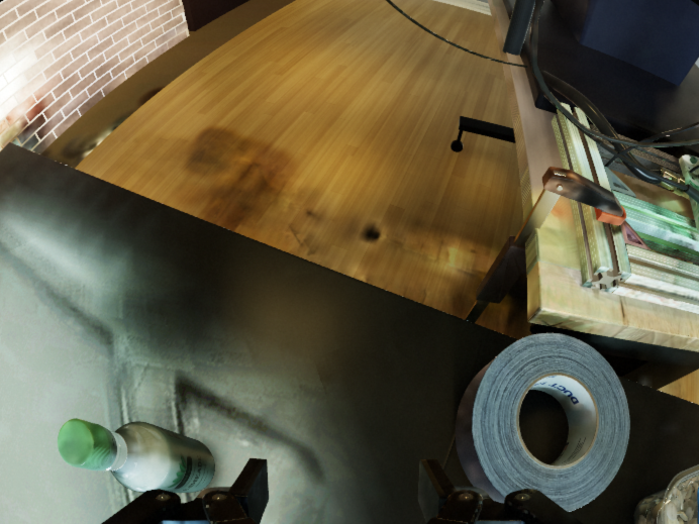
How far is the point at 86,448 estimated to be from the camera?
0.135 metres

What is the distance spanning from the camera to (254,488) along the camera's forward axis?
12.1 cm

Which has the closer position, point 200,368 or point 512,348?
point 512,348

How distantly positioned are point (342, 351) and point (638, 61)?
2.734ft

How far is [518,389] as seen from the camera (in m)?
0.271

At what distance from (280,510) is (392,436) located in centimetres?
11.3

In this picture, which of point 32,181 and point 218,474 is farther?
point 32,181

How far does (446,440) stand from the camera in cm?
29.4

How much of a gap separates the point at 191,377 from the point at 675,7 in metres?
0.986

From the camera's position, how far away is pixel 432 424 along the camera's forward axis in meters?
0.302

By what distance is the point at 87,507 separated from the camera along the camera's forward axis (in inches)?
9.46

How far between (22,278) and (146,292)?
0.690 feet

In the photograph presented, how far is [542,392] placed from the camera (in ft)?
1.032

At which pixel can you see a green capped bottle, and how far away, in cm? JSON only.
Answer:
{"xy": [161, 454], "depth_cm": 19.0}

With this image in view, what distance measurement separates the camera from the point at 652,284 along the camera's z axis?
0.290 m

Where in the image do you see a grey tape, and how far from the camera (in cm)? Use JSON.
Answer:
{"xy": [567, 367], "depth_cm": 27.9}

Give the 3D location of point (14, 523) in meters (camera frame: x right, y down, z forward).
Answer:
(-0.341, 0.269, 0.212)

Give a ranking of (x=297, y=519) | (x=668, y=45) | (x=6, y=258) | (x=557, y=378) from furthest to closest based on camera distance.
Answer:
(x=668, y=45), (x=6, y=258), (x=557, y=378), (x=297, y=519)

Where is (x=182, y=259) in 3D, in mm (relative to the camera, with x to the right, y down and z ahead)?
(-182, -2, 386)
